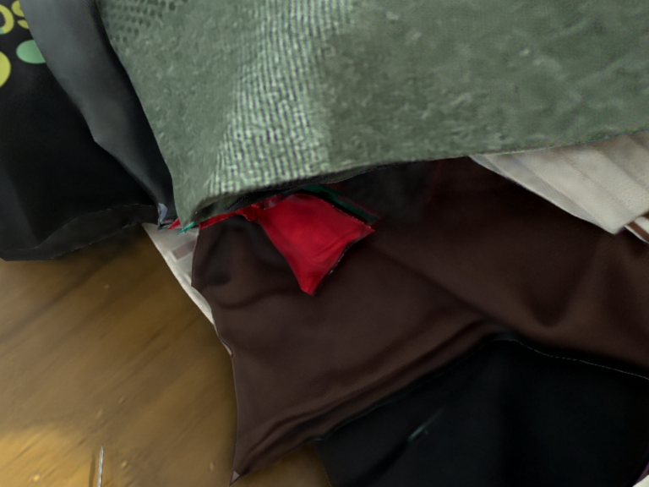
Q1. Tell me the distance from the viewpoint to point (340,333). A rough figure will do. Spell it out.
A1. twenty-two centimetres

Q2. Tell me the distance from the viewpoint to point (526,193). A rough figure will do. Spell it out.
A2. seventeen centimetres

Q3. Tell me the distance from the viewpoint to point (153,452). A rough figure will do. Spell it out.
A3. twenty-three centimetres

Q4. Tell me the distance from the viewpoint to point (508,365). A rough figure will do. Spell it out.
A4. nineteen centimetres

Q5. Tell me the distance from the viewpoint to point (21,61). A rough figure will do. Spell it out.
A5. seventeen centimetres

